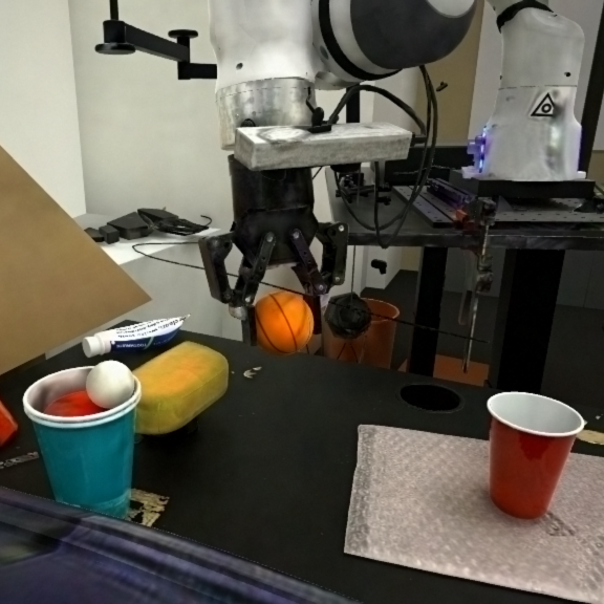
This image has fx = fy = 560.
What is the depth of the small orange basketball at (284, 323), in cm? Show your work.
Physical span ≈ 5.9 cm
Endpoints: (284, 291), (284, 355)
Span in the image = 355 - 291 = 64 px
Distance from the camera = focal length * physical span / span in the image = 560 * 5.9 / 64 = 51.6 cm
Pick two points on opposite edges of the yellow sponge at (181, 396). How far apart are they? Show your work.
Physical span ≈ 11.3 cm
Endpoints: (178, 345), (184, 440)
Span in the image = sqrt((184 - 178)^2 + (440 - 345)^2) = 95 px
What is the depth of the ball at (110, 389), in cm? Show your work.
Physical span ≈ 3.9 cm
Endpoints: (110, 360), (110, 408)
Span in the image = 408 - 360 = 48 px
Distance from the camera = focal length * physical span / span in the image = 560 * 3.9 / 48 = 45.5 cm
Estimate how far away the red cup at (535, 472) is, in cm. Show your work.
Physical span ≈ 10.7 cm
Endpoints: (535, 394), (535, 519)
Span in the image = 519 - 394 = 125 px
Distance from the camera = focal length * physical span / span in the image = 560 * 10.7 / 125 = 47.9 cm
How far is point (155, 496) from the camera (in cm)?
52.5
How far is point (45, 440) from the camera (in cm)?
44.2
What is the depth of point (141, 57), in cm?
172.7
